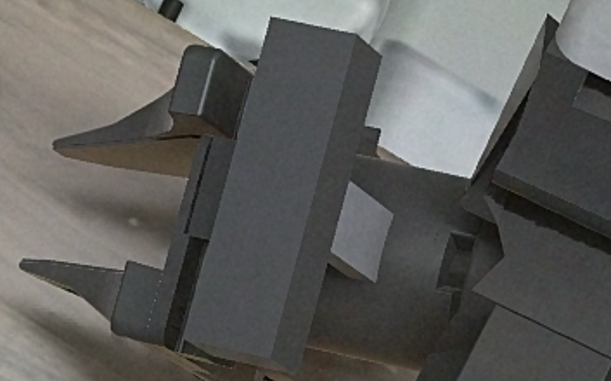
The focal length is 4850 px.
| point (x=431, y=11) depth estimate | 2.05 m. |
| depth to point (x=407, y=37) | 2.04 m. |
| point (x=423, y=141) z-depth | 2.03 m. |
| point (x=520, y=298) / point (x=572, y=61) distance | 0.07 m. |
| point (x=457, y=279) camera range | 1.35 m. |
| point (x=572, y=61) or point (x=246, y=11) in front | Point (x=572, y=61). |
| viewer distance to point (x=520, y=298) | 1.30 m. |
